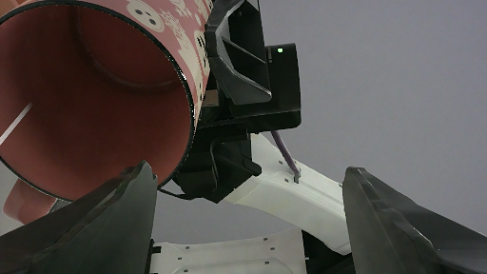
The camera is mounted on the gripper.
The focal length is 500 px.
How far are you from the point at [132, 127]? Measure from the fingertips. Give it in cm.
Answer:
Approximately 14.2 cm.
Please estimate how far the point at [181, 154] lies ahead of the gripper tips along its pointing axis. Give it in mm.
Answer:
The point at [181, 154]: 41 mm.
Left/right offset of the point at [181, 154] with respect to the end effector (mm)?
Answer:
Around 26 mm to the left.
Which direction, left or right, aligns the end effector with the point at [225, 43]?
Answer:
The point at [225, 43]? left.
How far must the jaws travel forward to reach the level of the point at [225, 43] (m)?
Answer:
That'd be 0.127 m.
